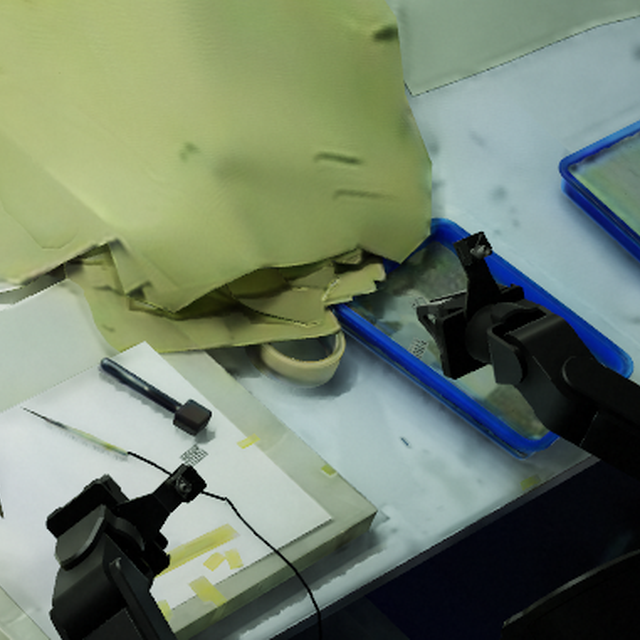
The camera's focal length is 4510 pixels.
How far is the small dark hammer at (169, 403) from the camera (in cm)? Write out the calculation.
True span: about 12.1 cm
Edge pixels: (101, 362), (206, 426)
Span in pixels = sqrt((206 - 101)^2 + (426 - 362)^2) = 123 px
Distance = focal length * true span / span in pixels = 4510 * 12.1 / 123 = 443.7 cm
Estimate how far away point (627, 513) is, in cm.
519.4
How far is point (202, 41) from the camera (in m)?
4.782
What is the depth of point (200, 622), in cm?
421.6
